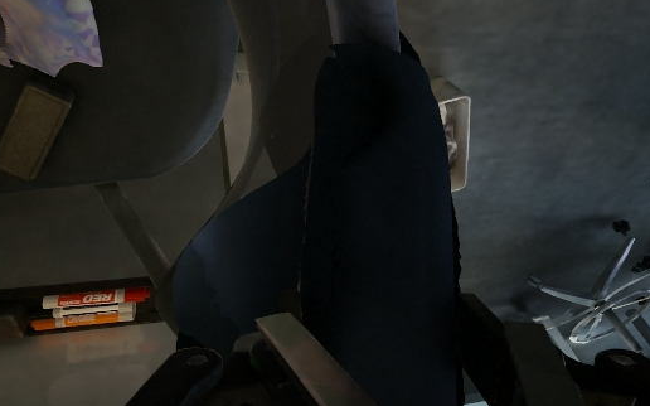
Q: What's the z-distance of the red marker at (x=58, y=300) from the camera?
A: 563 millimetres
Q: Give me the direct distance from the marker tray at (x=28, y=298) to the red marker at (x=58, y=300).
A: 44 millimetres
Q: I'm trying to figure out if the point at (x=170, y=296) or the orange marker at (x=92, y=319) is closer to the camera. Which?
A: the point at (x=170, y=296)
Q: Kindly provide the distance between the orange marker at (x=92, y=319) and the eraser at (x=19, y=138).
A: 243 millimetres
Q: If I'm looking through this camera, how far away is the marker tray at (x=28, y=298)?
A: 572 millimetres
Q: Please estimate how far the point at (x=465, y=354) lies from the point at (x=315, y=255).
A: 59 millimetres
Q: Which one's further back, the eraser at (x=19, y=138) or the point at (x=345, y=100)?
A: the eraser at (x=19, y=138)
Q: Let me know whether the point at (x=239, y=206) is farther from the camera than 500 millimetres. Return a boolean.
A: false
